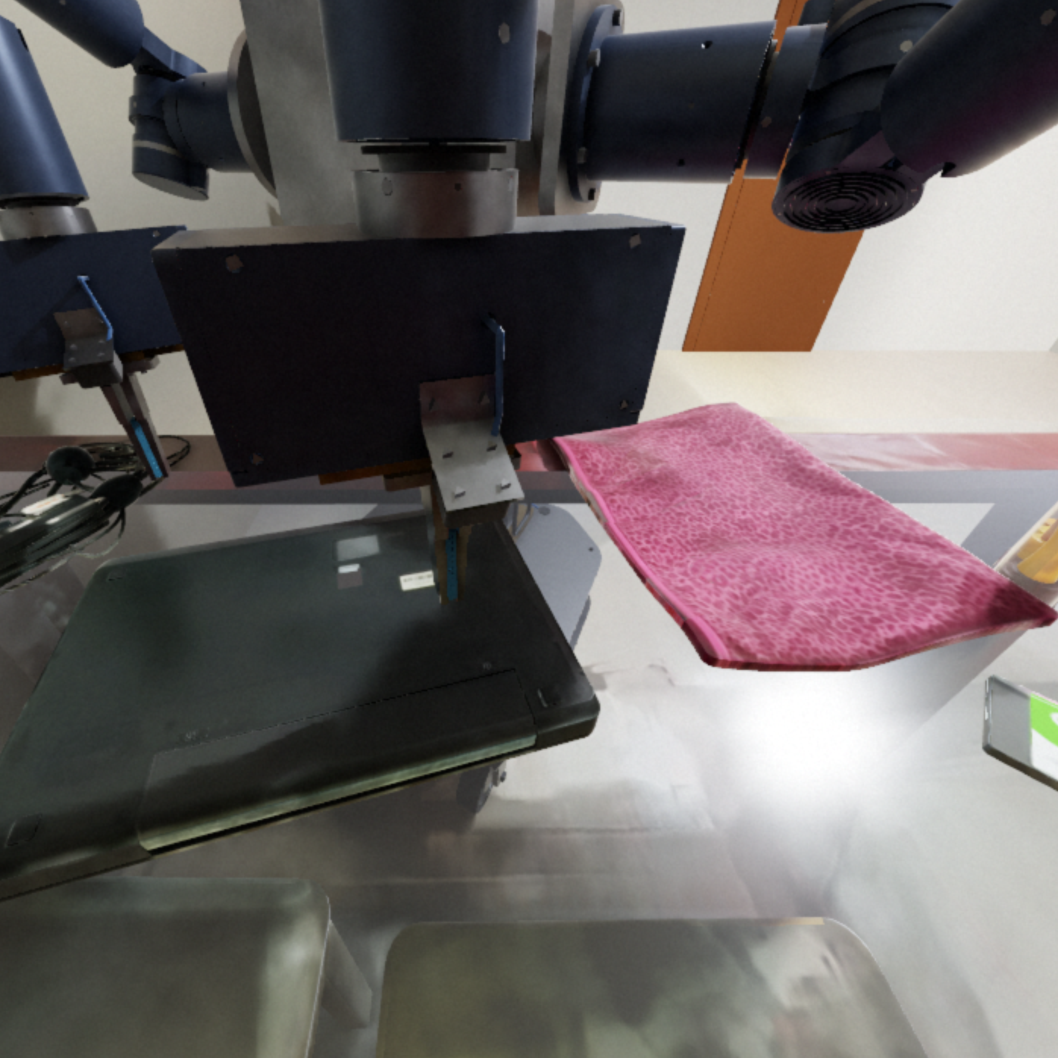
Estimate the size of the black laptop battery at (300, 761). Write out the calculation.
Physical span ≈ 20.7 cm
Endpoints: (141, 805), (525, 700)
Span in pixels = √((525 - 141)² + (805 - 700)²) = 398 px
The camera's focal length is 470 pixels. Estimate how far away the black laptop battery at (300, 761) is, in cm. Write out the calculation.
Depth = focal length · physical span / span in pixels = 470 · 20.7 / 398 = 24.4 cm
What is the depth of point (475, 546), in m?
0.392
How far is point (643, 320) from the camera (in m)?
0.170
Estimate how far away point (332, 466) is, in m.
0.167
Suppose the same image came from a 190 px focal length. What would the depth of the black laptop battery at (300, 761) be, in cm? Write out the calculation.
Depth = focal length · physical span / span in pixels = 190 · 20.7 / 398 = 9.9 cm
